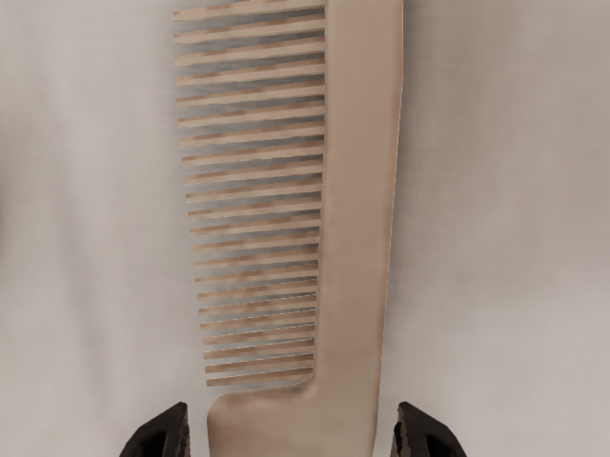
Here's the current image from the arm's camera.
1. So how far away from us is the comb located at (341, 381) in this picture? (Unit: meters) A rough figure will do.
Somewhere near 0.10 meters.
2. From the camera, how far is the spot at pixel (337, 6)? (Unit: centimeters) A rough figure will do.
Looks like 8 centimeters.
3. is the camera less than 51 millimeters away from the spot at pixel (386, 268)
Nope.
